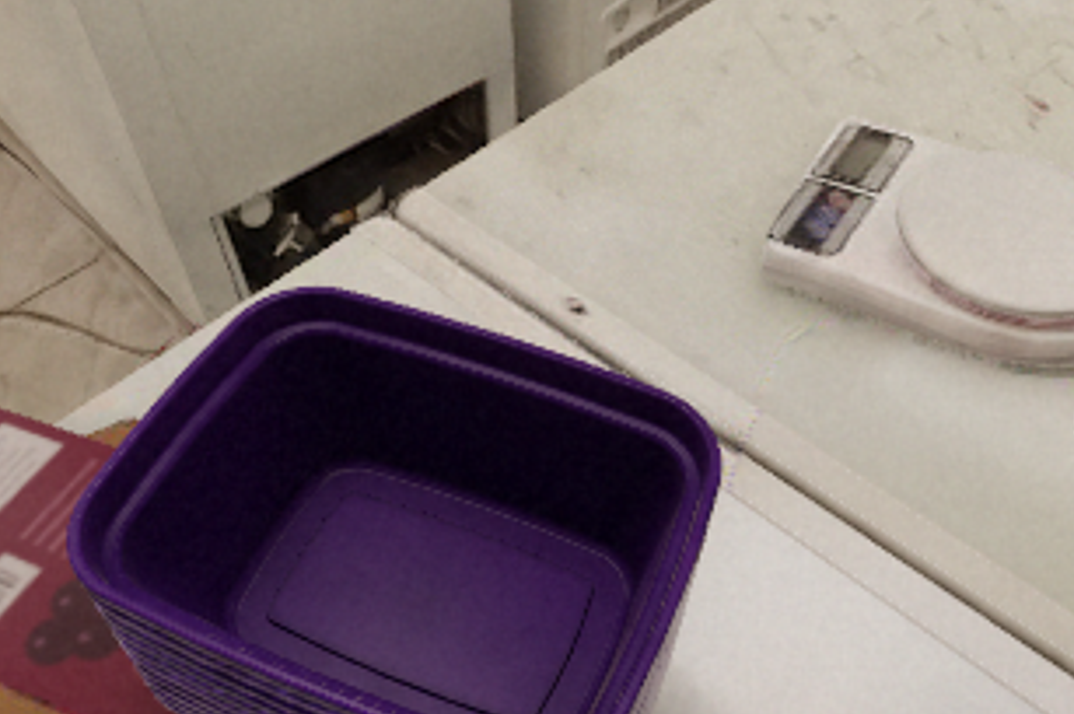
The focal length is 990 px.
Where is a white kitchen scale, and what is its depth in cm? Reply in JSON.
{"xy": [963, 253], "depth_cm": 49.7}
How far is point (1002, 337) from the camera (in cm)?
48.4
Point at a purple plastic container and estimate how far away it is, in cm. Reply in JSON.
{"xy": [393, 474], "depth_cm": 36.8}
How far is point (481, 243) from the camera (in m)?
0.55
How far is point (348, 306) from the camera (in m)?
0.33
